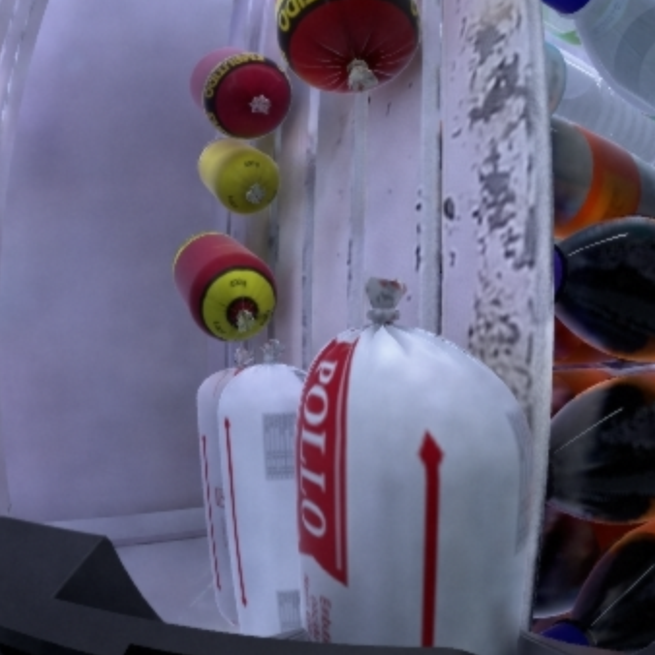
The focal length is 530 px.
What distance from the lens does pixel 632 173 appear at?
0.342 metres

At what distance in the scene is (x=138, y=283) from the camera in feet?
1.886

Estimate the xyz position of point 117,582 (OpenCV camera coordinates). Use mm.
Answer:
(-25, 28, 52)

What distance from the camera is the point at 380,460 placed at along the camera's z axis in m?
0.107

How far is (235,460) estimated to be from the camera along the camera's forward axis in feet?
0.838

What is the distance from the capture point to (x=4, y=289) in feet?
1.670

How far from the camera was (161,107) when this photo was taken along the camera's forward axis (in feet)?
1.895

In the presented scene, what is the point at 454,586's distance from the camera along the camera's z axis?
0.340 feet

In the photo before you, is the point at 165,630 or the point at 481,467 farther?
the point at 481,467

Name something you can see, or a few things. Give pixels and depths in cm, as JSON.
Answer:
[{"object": "soda bottle", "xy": [623, 469], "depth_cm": 22.3}, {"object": "yellow sausage", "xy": [221, 157], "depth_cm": 36.1}, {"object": "red sausage", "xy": [351, 41], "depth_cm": 19.1}]

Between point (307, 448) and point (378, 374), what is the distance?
2.7cm

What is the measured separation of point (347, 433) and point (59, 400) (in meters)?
0.525

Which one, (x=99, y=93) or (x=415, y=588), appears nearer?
(x=415, y=588)

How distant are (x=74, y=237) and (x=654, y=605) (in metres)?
0.610

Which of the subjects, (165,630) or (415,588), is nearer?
(165,630)

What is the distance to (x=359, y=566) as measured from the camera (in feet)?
0.359

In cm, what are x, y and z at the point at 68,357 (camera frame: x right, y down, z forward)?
(-28.9, 2.9, 54.1)

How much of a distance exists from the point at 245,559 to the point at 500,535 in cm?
18.3
